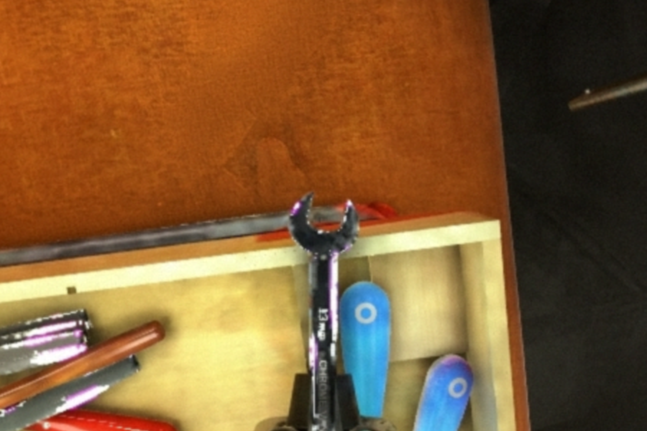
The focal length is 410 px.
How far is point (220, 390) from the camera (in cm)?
21.9
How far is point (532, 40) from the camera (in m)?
0.758
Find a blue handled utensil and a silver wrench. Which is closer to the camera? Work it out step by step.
Blue handled utensil: pixel (371, 306), depth: about 19.5 cm
Silver wrench: pixel (327, 303), depth: about 16.4 cm
Compare the depths: 16.4 < 19.5
Answer: silver wrench
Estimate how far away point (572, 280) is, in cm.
82.1
